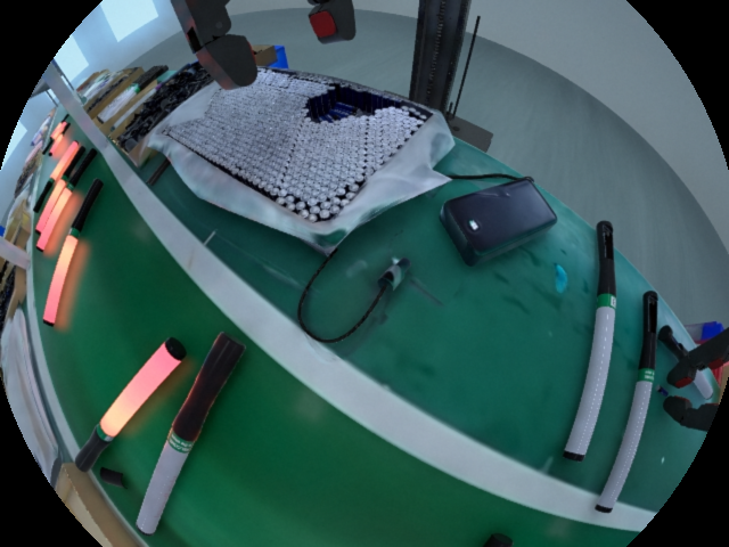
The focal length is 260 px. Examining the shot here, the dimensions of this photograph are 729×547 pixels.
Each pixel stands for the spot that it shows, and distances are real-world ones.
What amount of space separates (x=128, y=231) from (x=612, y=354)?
0.743 metres

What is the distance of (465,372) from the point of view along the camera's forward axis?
229 millimetres

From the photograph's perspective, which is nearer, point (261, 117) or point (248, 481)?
point (248, 481)

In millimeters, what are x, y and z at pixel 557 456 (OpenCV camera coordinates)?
(218, 206, 185)

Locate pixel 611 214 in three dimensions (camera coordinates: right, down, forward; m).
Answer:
(1.746, -0.415, 1.226)

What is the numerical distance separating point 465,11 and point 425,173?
645 millimetres

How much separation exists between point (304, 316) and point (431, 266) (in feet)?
0.461

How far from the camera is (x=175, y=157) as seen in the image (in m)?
0.299

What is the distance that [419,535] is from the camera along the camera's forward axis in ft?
0.541

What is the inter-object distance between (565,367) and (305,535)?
336 millimetres

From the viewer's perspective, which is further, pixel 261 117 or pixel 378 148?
pixel 261 117

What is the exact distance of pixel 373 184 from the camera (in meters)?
0.252

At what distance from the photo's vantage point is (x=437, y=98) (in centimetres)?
75.1

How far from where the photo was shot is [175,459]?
0.558 feet

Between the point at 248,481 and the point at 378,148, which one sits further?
the point at 378,148

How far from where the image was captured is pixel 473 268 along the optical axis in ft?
0.882

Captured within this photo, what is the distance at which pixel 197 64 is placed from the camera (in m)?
0.421
